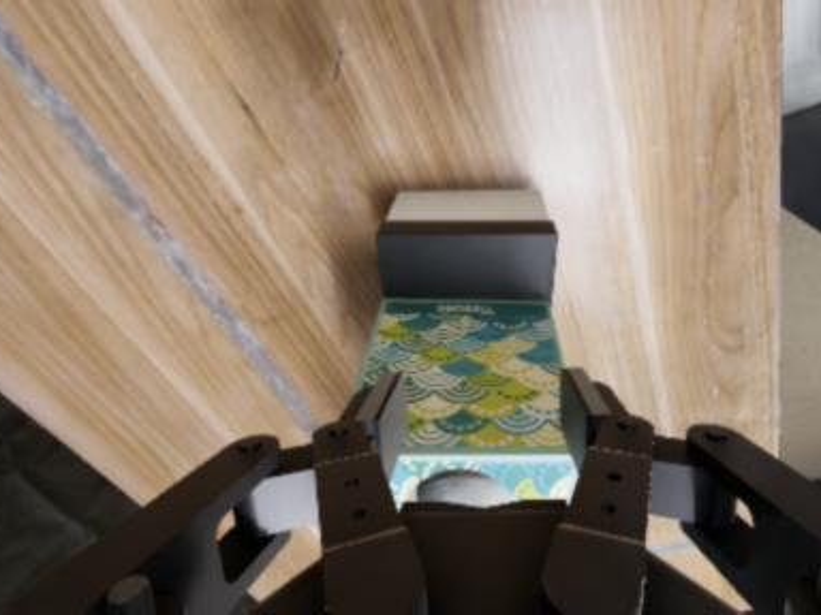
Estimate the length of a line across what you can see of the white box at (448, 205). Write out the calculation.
Physical size ≈ 10.8 cm
Opposite edges: (391, 205), (544, 205)
Apparent size = 544 - 391 = 153 px
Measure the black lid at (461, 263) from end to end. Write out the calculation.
Physical size ≈ 11.3 cm
Opposite edges: (378, 263), (555, 263)
Apparent size = 555 - 378 = 177 px
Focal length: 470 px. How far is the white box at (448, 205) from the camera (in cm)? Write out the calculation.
Distance from the camera = focal length · physical size / apparent size = 470 · 10.8 / 153 = 33.2 cm
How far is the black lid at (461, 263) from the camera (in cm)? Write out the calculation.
Distance from the camera = focal length · physical size / apparent size = 470 · 11.3 / 177 = 30.0 cm
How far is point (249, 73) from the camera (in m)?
0.312
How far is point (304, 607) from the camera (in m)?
0.065
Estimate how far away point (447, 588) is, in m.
0.067
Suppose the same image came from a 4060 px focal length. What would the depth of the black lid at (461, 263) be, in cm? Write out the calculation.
Distance from the camera = focal length · physical size / apparent size = 4060 · 11.3 / 177 = 259.2 cm
